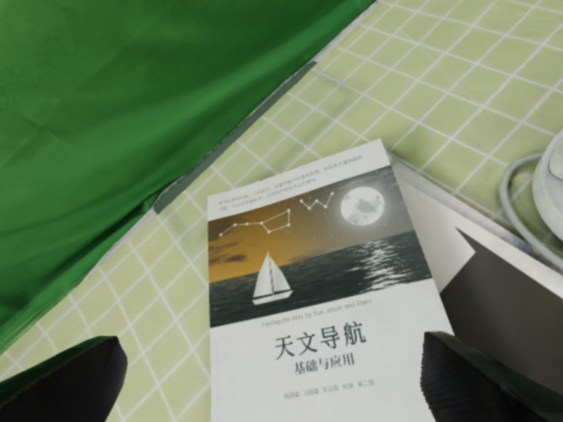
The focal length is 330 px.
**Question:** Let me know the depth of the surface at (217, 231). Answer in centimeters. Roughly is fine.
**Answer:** 33 cm.

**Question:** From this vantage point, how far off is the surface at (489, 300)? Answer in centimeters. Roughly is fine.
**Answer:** 25 cm.

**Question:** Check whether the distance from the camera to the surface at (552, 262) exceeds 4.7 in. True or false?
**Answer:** True.

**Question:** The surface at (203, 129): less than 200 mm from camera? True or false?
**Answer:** False.

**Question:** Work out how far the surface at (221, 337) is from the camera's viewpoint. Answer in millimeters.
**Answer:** 278 mm.

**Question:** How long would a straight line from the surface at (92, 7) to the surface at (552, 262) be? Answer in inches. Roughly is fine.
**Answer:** 17 in.

